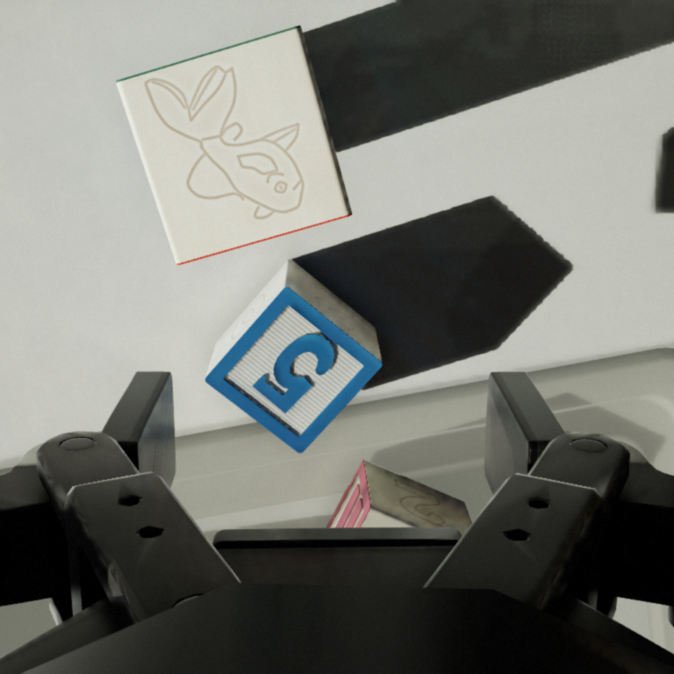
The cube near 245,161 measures 3.0 cm across.
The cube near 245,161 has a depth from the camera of 15.9 cm.
